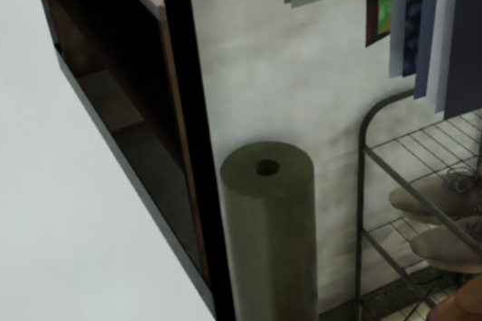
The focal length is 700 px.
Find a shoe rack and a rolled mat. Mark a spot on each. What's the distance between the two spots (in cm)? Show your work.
Shoe rack: at (369, 152), depth ≈ 119.0 cm
Rolled mat: at (282, 301), depth ≈ 113.1 cm
Offset in the image plane ≈ 28.6 cm
Depth offset = 119.0 - 113.1 = 5.9 cm
Straight-line distance = √(offset in the image plane² + depth offset²) = √(28.6² + 5.9²) = 29.2 cm
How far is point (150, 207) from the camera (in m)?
1.859
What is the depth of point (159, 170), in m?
2.047
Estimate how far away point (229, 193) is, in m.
1.022
